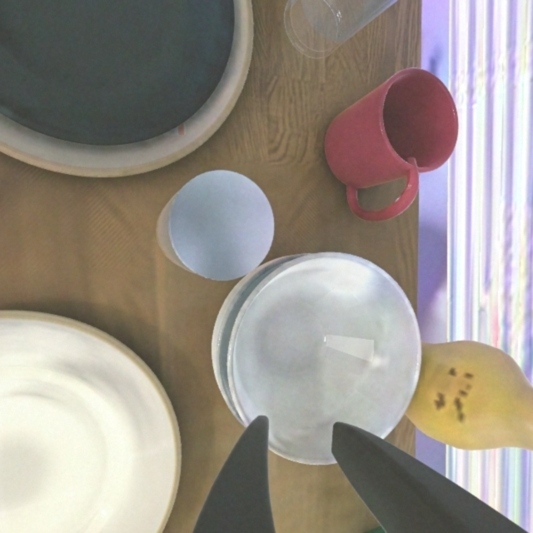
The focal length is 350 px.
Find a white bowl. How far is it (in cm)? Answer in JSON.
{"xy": [342, 354], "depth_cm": 31.4}
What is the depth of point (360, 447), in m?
0.120
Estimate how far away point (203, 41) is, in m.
0.277
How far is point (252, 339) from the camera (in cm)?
30.0
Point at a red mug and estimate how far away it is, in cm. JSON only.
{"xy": [409, 132], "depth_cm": 33.4}
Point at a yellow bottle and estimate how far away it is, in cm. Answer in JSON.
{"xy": [490, 414], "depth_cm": 22.5}
